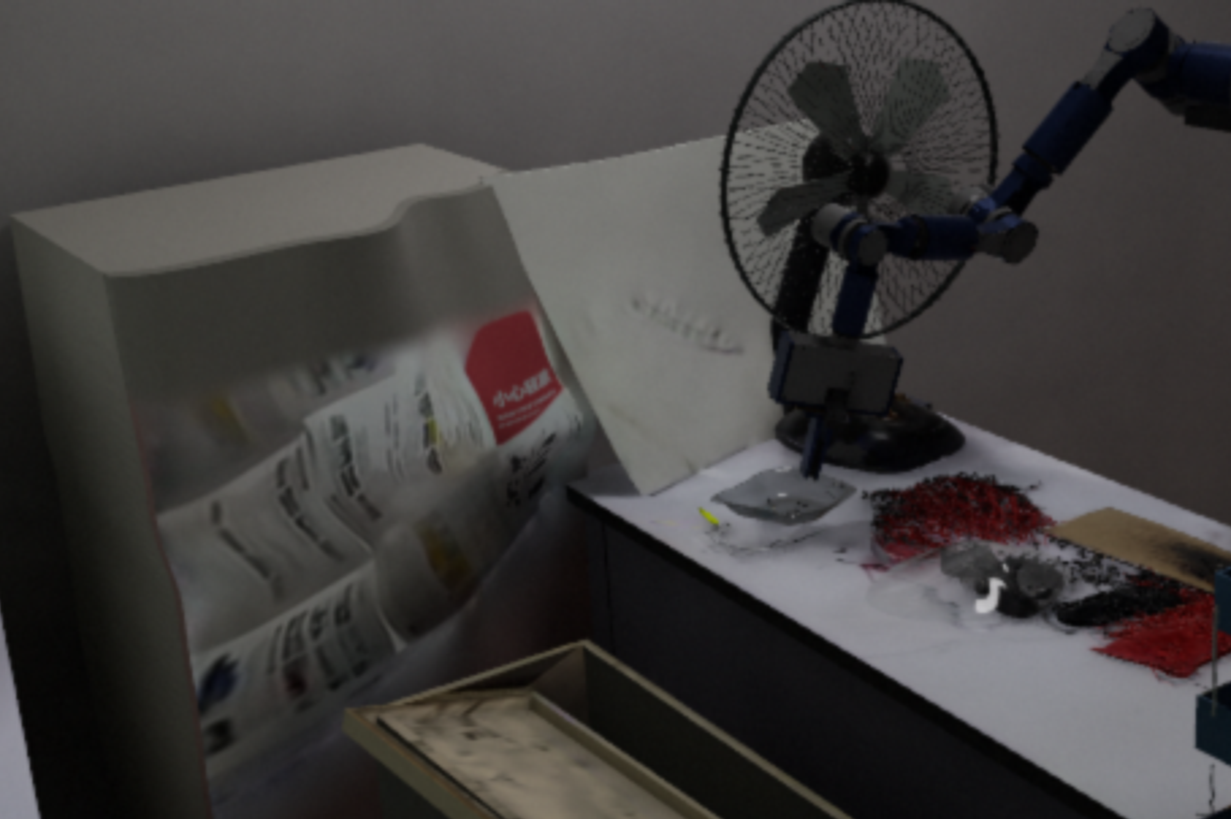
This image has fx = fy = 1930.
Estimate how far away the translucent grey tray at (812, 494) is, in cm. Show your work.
Actual span ≈ 18.3 cm
Edge pixels: (710, 497), (848, 497)
Apparent span = 848 - 710 = 138 px
Depth = focal length · actual span / apparent span = 1930 · 18.3 / 138 = 255.9 cm
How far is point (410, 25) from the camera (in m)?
2.915
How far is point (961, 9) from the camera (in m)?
3.470
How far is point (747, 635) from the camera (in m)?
2.424
